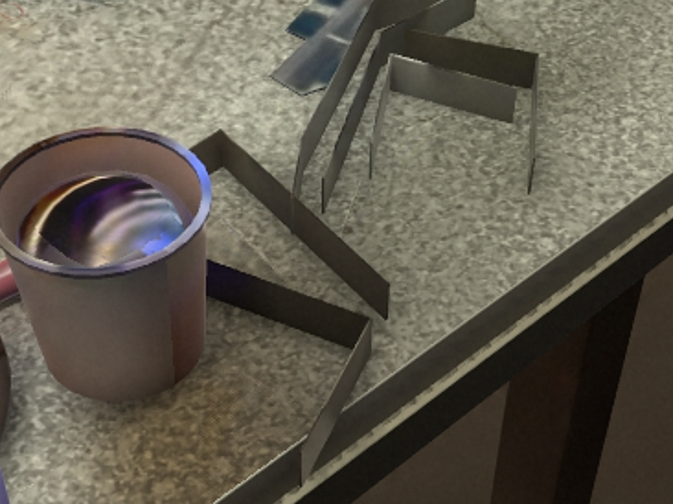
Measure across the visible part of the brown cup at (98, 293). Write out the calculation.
True span: about 11.3 cm
Opposite edges: (98, 126), (98, 400)
Apparent span = 400 - 126 = 274 px
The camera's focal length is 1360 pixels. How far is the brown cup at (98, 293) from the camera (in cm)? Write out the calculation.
Distance = focal length * true span / apparent span = 1360 * 11.3 / 274 = 56.1 cm
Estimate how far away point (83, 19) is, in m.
0.760
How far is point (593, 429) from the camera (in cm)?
83.9
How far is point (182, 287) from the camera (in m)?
0.537
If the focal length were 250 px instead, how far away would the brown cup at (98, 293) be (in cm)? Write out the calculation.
Distance = focal length * true span / apparent span = 250 * 11.3 / 274 = 10.3 cm
